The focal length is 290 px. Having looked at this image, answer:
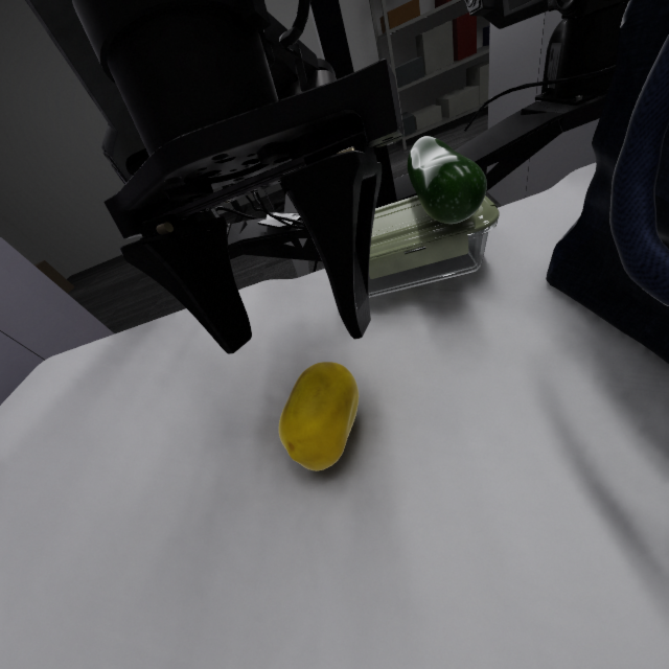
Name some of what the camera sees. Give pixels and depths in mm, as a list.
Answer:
- green cucumber [440, 170]: 194 mm
- yellow fruit [331, 412]: 166 mm

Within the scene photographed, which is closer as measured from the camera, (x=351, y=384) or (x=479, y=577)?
(x=479, y=577)

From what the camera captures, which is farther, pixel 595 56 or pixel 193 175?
pixel 595 56

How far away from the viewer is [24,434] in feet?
1.079

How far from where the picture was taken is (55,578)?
0.192m

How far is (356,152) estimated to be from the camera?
3.58 inches

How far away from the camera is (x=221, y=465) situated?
212mm

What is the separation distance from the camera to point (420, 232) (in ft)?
0.786

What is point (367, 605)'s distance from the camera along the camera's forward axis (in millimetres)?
132

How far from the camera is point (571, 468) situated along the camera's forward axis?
0.143 metres

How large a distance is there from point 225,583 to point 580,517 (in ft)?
0.595

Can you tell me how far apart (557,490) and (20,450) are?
48.1 centimetres

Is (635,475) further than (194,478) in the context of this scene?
No

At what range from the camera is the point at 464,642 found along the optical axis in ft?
0.379

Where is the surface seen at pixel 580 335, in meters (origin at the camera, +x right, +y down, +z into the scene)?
(0.164, 0.000, 0.192)

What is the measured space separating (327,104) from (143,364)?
0.365m

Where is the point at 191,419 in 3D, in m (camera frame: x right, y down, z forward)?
(-0.127, 0.076, 0.256)

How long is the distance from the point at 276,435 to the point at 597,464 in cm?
18.8
